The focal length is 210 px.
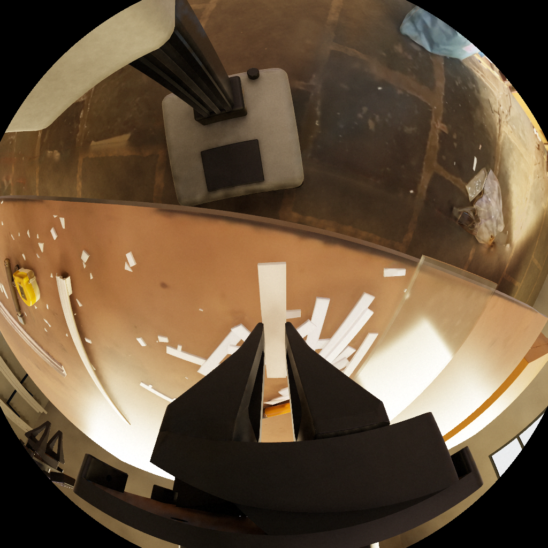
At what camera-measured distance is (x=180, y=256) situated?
15.3 centimetres

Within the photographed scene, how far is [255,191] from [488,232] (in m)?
1.45

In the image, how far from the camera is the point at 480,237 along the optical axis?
0.86 m

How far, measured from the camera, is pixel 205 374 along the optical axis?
20.8 cm

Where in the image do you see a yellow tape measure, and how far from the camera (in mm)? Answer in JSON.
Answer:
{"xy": [37, 295], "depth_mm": 166}

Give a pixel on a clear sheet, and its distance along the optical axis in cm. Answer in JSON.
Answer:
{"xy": [451, 294], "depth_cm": 16.5}

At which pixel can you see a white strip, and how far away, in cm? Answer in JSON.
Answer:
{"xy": [352, 329], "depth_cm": 17.7}

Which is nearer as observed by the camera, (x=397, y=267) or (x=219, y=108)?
(x=397, y=267)

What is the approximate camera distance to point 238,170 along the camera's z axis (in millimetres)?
630

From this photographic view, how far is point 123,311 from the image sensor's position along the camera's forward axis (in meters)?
0.18

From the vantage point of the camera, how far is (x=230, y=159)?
2.009ft

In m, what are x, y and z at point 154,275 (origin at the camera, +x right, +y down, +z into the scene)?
(-0.102, 0.002, 0.160)

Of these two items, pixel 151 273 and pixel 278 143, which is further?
pixel 278 143

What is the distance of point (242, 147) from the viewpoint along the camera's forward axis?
59.6 centimetres

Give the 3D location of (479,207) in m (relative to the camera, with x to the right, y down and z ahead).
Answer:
(1.232, -0.397, 0.780)

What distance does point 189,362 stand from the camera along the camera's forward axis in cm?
20.8

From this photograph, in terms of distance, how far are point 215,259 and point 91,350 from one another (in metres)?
0.27

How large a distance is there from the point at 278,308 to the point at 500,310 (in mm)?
366

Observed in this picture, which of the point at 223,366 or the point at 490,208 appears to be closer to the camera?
the point at 223,366

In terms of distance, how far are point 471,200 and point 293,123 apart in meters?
1.15
